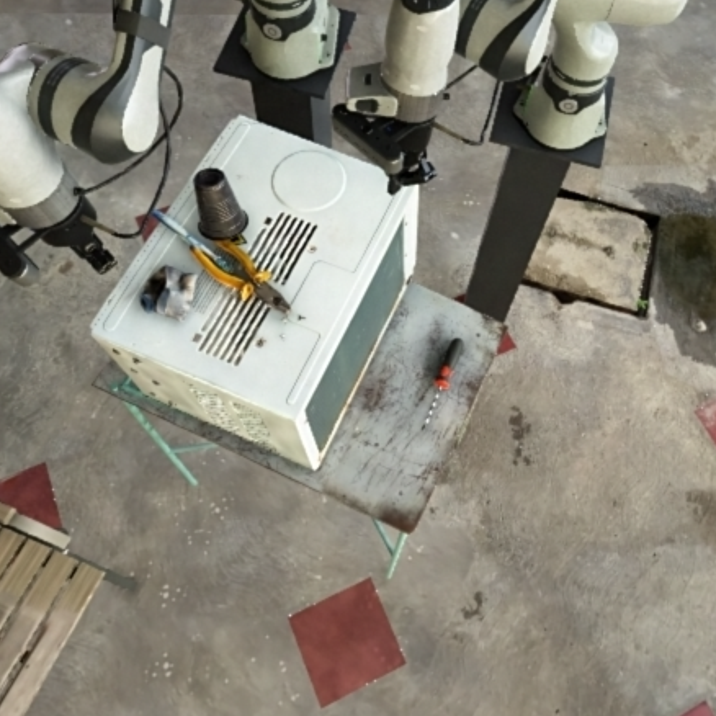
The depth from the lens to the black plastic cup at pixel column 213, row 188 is 3.8 ft.
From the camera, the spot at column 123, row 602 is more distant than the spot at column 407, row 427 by 2.2 ft.
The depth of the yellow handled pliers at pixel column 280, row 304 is 3.9 ft.
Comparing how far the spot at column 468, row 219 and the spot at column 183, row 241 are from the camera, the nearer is the spot at column 183, row 241.
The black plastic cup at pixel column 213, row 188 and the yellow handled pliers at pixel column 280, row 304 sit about 0.6 ft from each other.
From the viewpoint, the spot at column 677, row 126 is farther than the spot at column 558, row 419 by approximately 1.4 ft.
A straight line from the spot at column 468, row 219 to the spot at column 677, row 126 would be 3.0 ft long.
